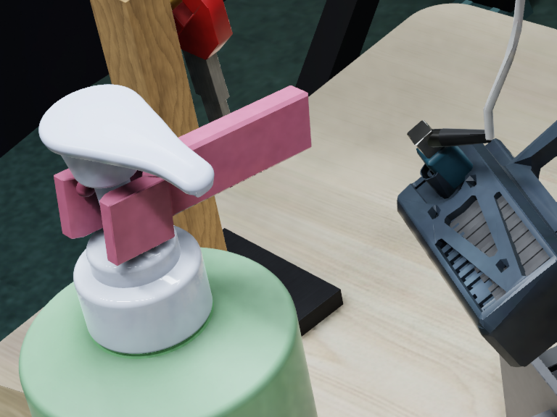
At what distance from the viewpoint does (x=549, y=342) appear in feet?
1.648

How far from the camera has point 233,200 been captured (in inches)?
33.14

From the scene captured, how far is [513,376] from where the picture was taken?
66.5 centimetres

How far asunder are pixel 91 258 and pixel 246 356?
4.9cm

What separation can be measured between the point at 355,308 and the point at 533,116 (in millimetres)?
158

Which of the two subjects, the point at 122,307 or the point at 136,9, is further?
the point at 136,9

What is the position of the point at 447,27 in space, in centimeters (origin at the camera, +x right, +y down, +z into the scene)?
(9.0, -9.7, 93.4)

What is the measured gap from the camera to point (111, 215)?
43.8 centimetres

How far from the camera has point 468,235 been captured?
51.3cm

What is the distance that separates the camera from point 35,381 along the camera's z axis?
18.56 inches

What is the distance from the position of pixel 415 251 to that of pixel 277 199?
0.082 meters

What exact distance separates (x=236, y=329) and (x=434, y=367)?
27.0cm

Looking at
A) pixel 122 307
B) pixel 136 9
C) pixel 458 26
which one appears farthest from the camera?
pixel 458 26

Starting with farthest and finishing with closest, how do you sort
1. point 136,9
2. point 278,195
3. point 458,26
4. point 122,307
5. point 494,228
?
point 458,26, point 278,195, point 136,9, point 494,228, point 122,307

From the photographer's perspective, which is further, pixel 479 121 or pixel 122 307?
pixel 479 121

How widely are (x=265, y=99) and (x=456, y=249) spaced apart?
7.6cm

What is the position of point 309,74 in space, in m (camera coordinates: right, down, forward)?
(0.034, -0.146, 1.912)

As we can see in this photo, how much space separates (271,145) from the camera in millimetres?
480

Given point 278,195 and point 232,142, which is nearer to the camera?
point 232,142

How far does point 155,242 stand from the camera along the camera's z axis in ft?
1.481

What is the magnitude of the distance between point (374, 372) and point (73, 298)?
10.20 inches

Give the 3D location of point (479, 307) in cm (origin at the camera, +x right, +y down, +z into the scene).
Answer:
(5.7, 2.8, 49.4)

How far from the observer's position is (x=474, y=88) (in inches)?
34.81
